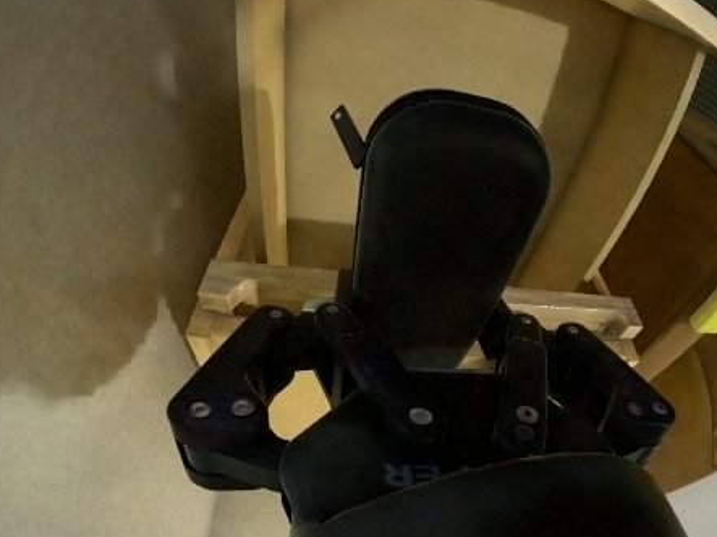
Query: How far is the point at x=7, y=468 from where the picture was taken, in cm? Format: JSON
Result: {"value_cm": 13.4}
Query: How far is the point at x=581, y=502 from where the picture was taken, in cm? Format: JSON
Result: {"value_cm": 3.1}
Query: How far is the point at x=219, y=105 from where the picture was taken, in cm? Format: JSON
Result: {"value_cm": 48.0}
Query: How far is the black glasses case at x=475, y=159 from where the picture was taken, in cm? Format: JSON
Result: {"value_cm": 9.2}
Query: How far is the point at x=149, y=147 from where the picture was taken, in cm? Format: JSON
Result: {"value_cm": 31.4}
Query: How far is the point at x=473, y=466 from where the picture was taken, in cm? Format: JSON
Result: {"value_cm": 6.7}
